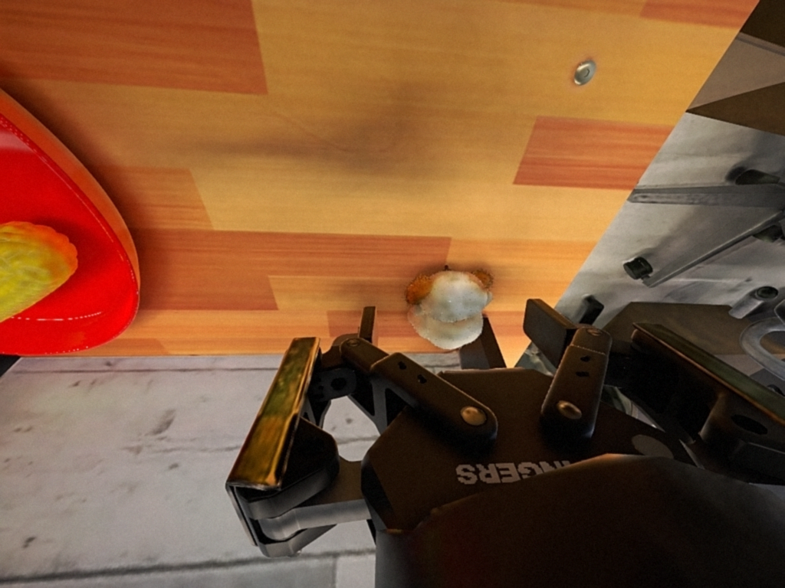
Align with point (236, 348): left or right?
Left
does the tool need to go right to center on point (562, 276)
Yes
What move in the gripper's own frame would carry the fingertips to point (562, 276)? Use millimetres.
Right 78 mm, up 16 mm, forward 14 mm
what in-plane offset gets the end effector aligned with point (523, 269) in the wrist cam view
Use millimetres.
Right 49 mm, up 21 mm
